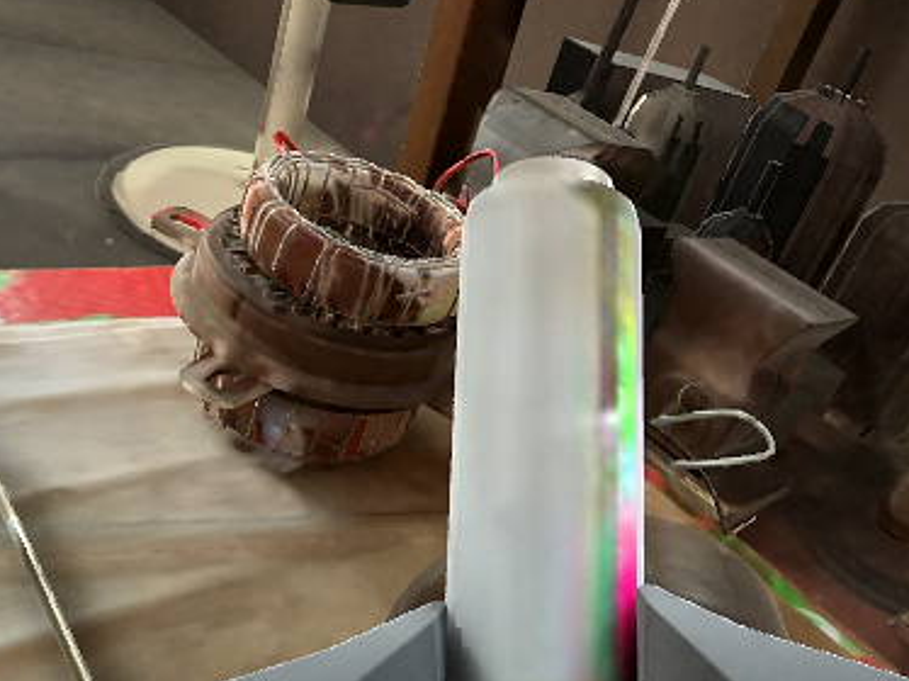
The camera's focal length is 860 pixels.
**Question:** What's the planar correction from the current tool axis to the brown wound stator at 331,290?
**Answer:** left by 71 mm, up by 20 mm

